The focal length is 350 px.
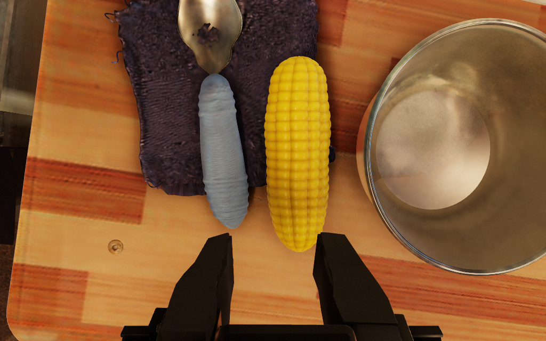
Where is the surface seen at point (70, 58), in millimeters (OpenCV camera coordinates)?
(-109, -60, 186)

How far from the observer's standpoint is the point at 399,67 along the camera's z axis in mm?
154

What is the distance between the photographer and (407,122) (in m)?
0.202

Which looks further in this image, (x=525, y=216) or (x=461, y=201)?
(x=461, y=201)

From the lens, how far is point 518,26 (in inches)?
6.21

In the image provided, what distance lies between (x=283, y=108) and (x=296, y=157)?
23 mm

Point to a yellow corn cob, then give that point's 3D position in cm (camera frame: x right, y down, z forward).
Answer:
(300, 142), at (1.3, -1.3, 15.8)

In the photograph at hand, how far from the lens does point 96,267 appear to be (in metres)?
0.194

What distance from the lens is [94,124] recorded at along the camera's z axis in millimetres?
189

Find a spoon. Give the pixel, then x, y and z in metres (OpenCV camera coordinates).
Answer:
(225,143), at (-0.024, -0.014, 0.174)

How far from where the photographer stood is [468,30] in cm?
16.0

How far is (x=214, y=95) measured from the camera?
17.4cm

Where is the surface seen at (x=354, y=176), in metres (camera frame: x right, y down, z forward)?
(0.048, 0.004, 0.203)

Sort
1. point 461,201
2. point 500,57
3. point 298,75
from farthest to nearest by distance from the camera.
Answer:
1. point 461,201
2. point 500,57
3. point 298,75

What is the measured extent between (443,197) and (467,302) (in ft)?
0.226

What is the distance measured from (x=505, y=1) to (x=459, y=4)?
0.095ft

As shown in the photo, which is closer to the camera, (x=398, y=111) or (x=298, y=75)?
(x=298, y=75)

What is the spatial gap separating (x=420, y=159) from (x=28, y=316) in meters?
0.241

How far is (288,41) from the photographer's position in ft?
0.602
